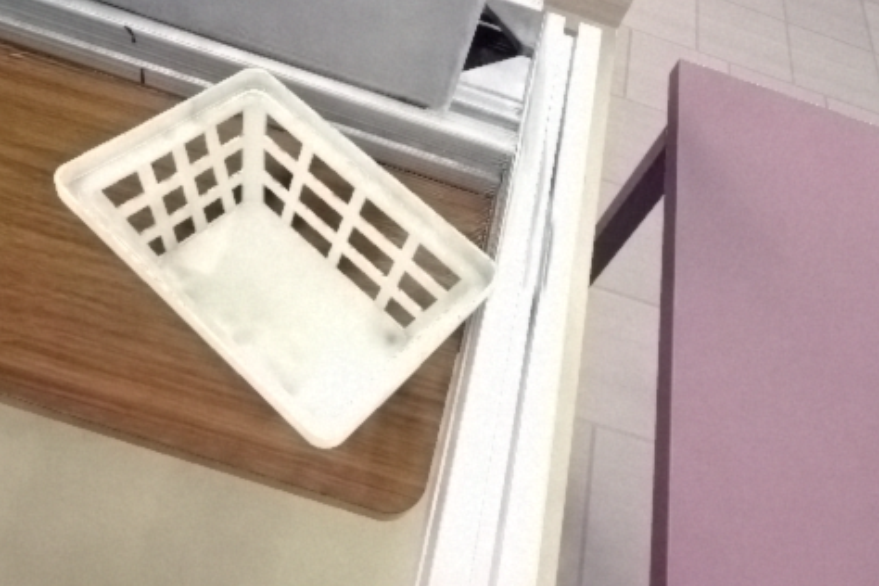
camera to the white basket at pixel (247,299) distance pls Maybe 317 mm.
